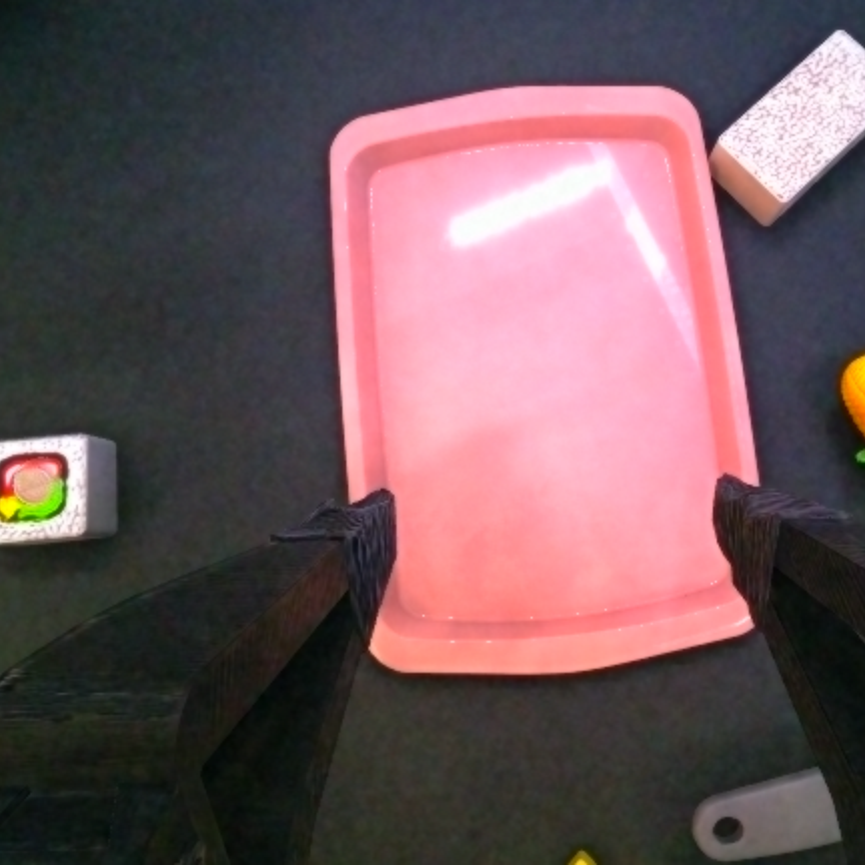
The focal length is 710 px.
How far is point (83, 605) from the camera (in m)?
0.27
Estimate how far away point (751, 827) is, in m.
0.22
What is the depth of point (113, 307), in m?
0.29
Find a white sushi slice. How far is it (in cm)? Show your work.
Position in the image: (57, 493)
Edges: (44, 436), (49, 542)
Apparent size = sqrt((49 - 44)**2 + (542 - 436)**2) = 106 px
Physical size ~ 3.8 cm
Depth = focal length * physical size / apparent size = 710 * 3.8 / 106 = 25.5 cm
